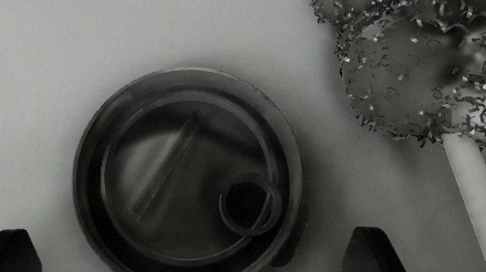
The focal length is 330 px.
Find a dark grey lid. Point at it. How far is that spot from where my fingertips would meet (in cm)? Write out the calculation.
Where the fingertips would meet: at (192, 206), depth ≈ 10.3 cm
Dark grey lid: at (197, 187), depth ≈ 12.4 cm
Ahead = object depth - fingertip depth = 12.4 - 10.3 = 2.1 cm
Right of the fingertips ≈ 0.1 cm
Down from the fingertips ≈ 0.0 cm
Total distance = √(ahead² + right² + down²) = √(2.1² + 0.1² + 0.0²) = 2.1 cm
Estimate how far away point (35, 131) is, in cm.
14.0
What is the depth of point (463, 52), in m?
0.100
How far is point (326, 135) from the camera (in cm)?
14.2
